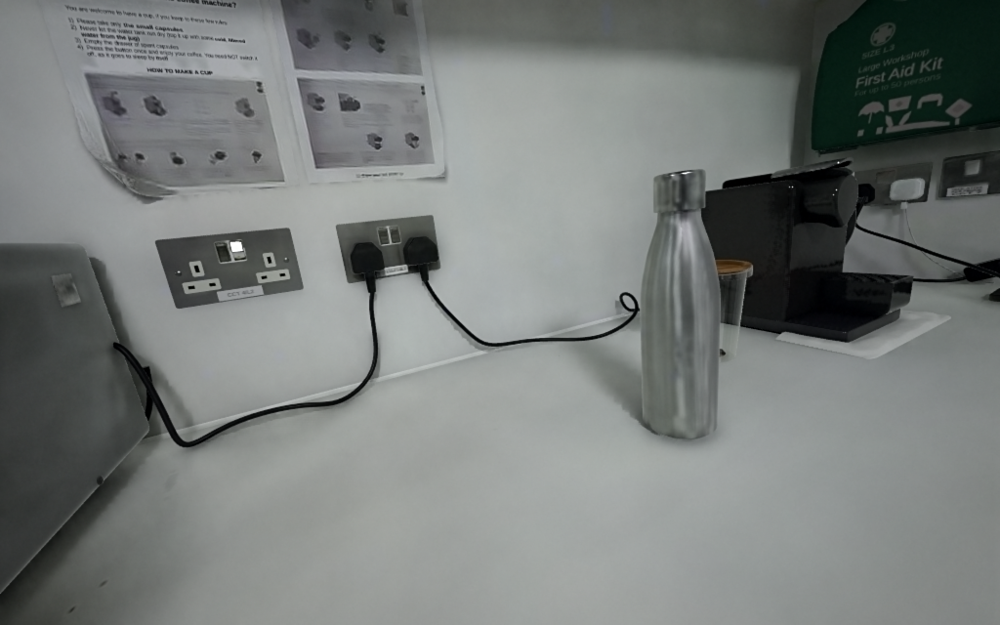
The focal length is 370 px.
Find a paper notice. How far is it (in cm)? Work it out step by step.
Position in the image: (351, 54)
Opposite edges: (290, 99), (432, 76)
Size in the image = sqrt((432 - 290)^2 + (99 - 76)^2) = 144 px
Physical size ≈ 20.1 cm
Distance = focal length * physical size / size in the image = 370 * 20.1 / 144 = 51.6 cm
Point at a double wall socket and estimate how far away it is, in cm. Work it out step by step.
Position in the image: (276, 265)
Opposite edges: (224, 233), (234, 299)
Size in the image = sqrt((234 - 224)^2 + (299 - 233)^2) = 67 px
Physical size ≈ 8.7 cm
Distance = focal length * physical size / size in the image = 370 * 8.7 / 67 = 48.0 cm
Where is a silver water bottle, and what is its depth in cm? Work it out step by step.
Position in the image: (686, 339)
Opposite edges: (680, 210), (680, 439)
Size in the image = 439 - 210 = 229 px
Physical size ≈ 21.3 cm
Distance = focal length * physical size / size in the image = 370 * 21.3 / 229 = 34.4 cm
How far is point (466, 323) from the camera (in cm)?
65.4
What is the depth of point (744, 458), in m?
0.33
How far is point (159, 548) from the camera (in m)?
0.30
